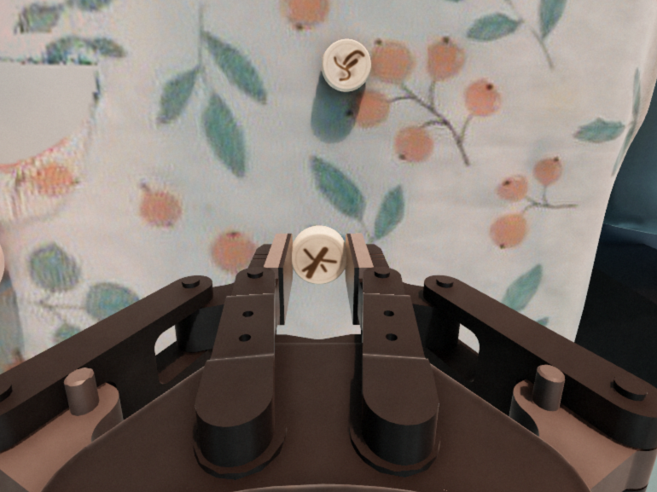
Tell me how far into the scene point (86,467) sits, measured from the camera. (Unit: cm) Return JSON.
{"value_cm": 6.0}
How much farther away does point (165,336) sit than point (261,46)? (Unit: cm) Return JSON.
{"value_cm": 6.5}
What distance is point (209,1) from the camera at? (Unit: cm) Return JSON.
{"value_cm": 16.8}
How much extra depth does point (30,216) have over point (501,375)? (Unit: cm) Return JSON.
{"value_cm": 11.7}
